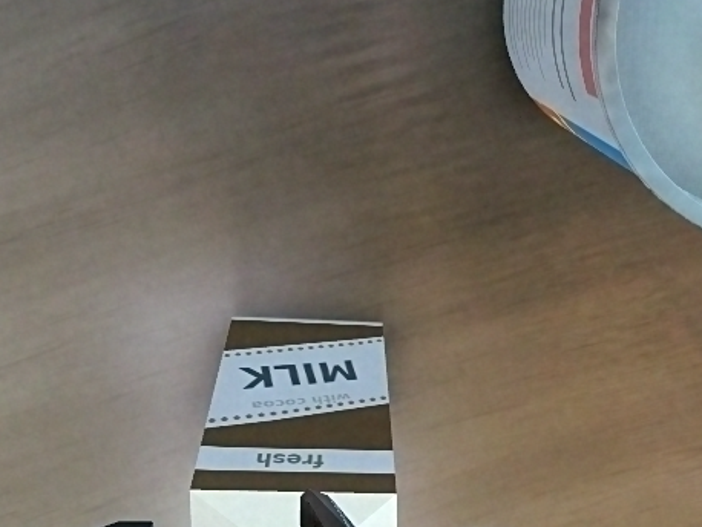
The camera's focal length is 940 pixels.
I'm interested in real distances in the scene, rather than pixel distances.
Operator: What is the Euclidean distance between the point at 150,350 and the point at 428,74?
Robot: About 9.5 centimetres
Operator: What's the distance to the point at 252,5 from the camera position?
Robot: About 20.9 centimetres
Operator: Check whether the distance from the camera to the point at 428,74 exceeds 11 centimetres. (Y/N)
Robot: Y
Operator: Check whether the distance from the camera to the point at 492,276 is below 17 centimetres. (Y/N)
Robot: N
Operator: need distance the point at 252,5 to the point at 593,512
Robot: About 15.4 centimetres
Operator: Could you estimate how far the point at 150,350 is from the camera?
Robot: About 23.3 centimetres
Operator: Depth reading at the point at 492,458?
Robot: About 24.3 centimetres
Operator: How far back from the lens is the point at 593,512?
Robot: About 24.9 centimetres
